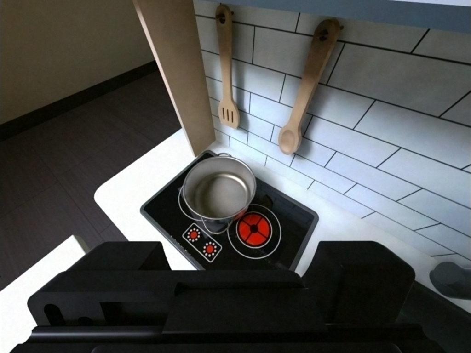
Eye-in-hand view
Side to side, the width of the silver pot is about twelve centimetres.
